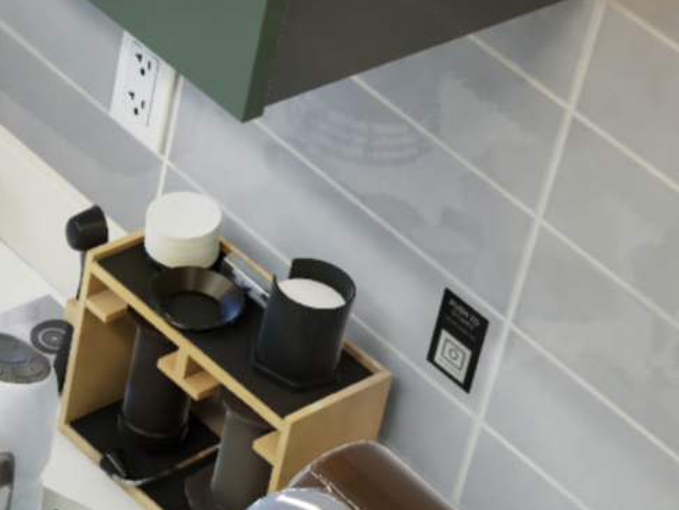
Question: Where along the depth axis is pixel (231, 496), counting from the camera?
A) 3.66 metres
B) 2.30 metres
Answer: B)

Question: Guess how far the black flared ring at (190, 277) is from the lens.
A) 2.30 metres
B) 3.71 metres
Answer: A)

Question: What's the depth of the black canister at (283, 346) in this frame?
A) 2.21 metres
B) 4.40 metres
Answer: A)

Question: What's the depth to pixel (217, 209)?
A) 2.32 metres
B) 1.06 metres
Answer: A)

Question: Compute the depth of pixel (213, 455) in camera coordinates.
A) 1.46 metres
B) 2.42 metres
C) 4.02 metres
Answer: B)

